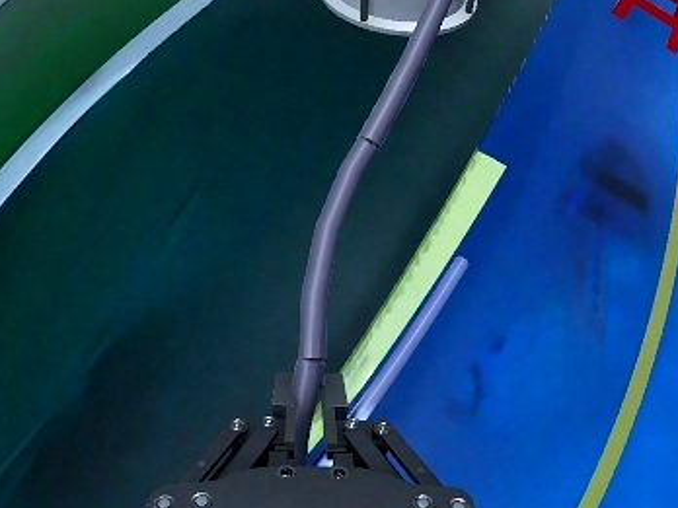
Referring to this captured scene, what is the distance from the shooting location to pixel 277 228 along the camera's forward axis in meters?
0.33

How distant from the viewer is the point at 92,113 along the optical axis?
15.11 inches

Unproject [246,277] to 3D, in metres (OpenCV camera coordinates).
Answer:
(-0.062, 0.015, 0.314)

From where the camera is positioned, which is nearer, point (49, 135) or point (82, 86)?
point (49, 135)

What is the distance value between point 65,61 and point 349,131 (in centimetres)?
32.4

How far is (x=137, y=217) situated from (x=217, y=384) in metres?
0.14

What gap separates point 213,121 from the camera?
1.233ft

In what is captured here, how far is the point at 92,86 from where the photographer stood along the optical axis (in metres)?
0.40

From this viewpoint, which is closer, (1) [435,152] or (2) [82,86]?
(1) [435,152]

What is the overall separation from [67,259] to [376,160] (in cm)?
24.6

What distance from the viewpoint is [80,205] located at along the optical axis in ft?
1.11

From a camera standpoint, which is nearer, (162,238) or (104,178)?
(162,238)

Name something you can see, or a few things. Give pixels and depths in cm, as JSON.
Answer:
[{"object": "metal rail", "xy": [4, 187], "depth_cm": 34.6}]

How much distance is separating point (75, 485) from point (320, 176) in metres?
0.28

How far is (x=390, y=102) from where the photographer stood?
0.18 meters

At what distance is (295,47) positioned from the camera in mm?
419

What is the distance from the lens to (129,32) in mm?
445

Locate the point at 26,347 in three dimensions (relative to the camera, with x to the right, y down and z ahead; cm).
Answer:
(-22.2, 6.4, 28.5)
